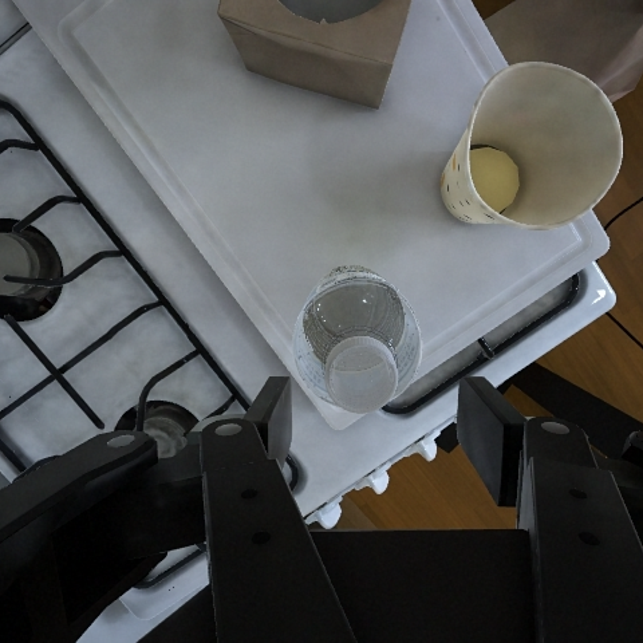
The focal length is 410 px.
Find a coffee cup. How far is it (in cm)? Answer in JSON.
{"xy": [571, 139], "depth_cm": 25.6}
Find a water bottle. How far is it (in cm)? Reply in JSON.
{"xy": [371, 316], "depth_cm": 17.0}
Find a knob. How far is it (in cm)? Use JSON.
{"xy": [379, 484], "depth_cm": 46.1}
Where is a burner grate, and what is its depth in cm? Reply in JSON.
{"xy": [43, 208], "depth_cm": 34.5}
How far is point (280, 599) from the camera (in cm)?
4.0
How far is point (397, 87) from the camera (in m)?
0.32
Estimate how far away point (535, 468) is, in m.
0.06
